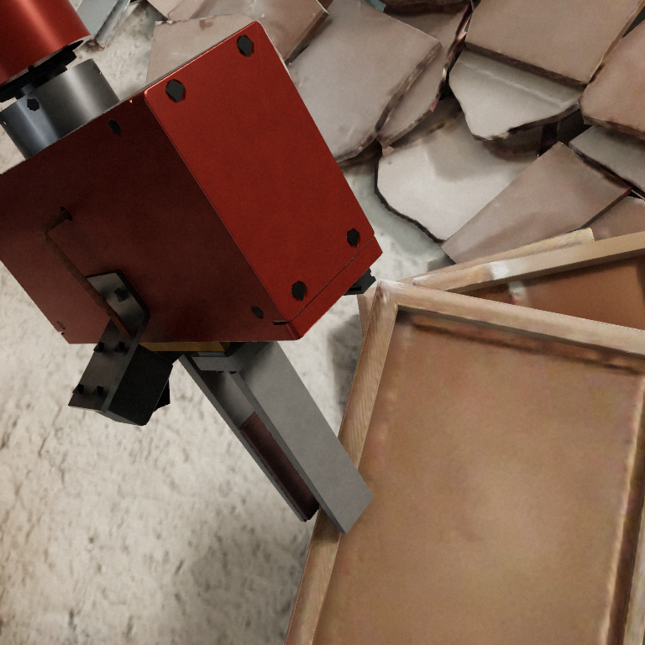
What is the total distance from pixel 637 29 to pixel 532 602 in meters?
0.326

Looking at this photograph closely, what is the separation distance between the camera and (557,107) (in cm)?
42.9

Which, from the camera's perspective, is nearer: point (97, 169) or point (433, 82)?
point (97, 169)

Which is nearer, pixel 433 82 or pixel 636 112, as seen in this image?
pixel 636 112

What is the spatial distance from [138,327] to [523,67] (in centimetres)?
32.3

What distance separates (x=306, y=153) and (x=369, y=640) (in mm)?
197

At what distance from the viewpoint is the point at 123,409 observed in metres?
0.234

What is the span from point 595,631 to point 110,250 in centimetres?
23.0

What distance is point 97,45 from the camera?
24.87 inches

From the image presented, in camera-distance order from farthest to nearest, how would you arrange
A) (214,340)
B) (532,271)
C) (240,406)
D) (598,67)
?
(598,67) → (532,271) → (240,406) → (214,340)

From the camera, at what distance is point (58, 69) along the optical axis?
226 millimetres

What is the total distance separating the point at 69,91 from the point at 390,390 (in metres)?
0.176

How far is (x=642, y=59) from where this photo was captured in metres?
0.410

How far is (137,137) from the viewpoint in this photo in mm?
178

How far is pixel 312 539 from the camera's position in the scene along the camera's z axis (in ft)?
0.971

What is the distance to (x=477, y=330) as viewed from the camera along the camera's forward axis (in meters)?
0.320

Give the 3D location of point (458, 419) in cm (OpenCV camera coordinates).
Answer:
(5.8, 4.2, 30.9)

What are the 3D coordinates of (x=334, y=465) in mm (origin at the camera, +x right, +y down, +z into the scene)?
(5, 57, 286)

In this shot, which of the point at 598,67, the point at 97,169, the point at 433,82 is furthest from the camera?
the point at 433,82

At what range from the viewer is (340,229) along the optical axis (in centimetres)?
20.4

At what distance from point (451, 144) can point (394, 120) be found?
4.1cm

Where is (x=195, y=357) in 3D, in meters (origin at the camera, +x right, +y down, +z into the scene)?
(-0.044, 0.012, 0.248)

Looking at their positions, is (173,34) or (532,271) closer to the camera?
(532,271)
